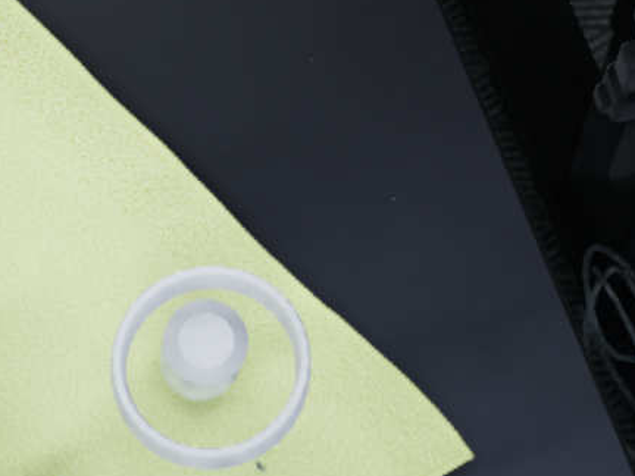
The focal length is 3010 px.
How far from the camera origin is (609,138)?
1.95 m

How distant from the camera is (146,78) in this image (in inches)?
55.81

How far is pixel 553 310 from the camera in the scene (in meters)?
1.39

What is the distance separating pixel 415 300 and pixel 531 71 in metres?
0.78

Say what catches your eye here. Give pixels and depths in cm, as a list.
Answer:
- controller (230, 454): 123.1 cm

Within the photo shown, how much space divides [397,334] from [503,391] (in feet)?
0.18

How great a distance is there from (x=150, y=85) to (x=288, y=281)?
0.385 ft

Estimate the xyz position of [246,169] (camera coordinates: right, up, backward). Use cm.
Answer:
(-3.3, 3.2, -140.4)

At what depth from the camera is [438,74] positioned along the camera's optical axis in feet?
4.67

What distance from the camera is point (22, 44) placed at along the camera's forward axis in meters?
1.42

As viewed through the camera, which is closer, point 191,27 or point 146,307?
point 146,307

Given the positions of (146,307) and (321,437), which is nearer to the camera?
(146,307)

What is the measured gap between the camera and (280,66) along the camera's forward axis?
1.42 m

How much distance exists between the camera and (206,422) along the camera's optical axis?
1.36 metres

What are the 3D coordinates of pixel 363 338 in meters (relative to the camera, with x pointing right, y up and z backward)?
(0.021, -0.046, -1.375)

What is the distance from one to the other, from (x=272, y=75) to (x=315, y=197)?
2.53 inches

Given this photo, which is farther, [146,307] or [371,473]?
[371,473]

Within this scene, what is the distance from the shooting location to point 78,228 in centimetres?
138.8
